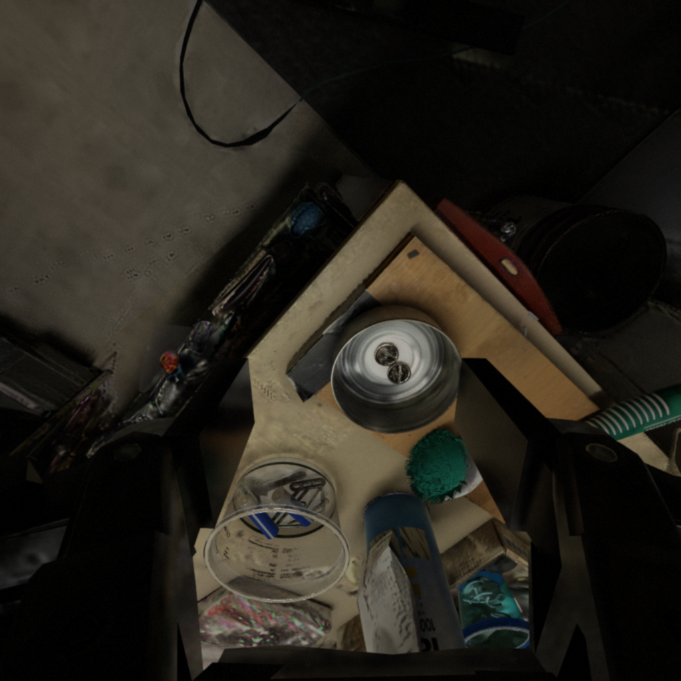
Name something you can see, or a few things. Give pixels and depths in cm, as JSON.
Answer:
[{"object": "clear plastic tub", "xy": [253, 574], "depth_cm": 32.5}, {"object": "round metal tin", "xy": [437, 373], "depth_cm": 27.6}]

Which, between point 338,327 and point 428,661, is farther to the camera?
point 338,327

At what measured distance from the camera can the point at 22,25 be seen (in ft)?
2.97

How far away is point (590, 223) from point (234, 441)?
1.08 metres

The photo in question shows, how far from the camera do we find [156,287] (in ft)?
3.93

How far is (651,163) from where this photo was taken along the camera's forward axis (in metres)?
0.93

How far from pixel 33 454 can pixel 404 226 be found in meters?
1.79

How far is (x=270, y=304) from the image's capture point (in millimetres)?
422

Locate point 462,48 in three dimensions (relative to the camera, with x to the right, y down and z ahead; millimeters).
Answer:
(315, -752, 938)

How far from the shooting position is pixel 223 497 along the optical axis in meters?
0.08

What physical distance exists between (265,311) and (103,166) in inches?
38.35

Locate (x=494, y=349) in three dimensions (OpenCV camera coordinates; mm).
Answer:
(114, 7, 270)

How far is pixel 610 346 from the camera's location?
0.74 m

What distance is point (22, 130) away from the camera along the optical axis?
3.284ft

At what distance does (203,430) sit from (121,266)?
131.6 cm

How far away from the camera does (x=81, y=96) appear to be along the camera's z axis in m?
0.97

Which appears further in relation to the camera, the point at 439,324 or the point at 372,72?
the point at 372,72

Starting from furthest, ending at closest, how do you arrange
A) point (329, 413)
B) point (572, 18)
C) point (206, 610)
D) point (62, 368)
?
point (62, 368) → point (572, 18) → point (206, 610) → point (329, 413)
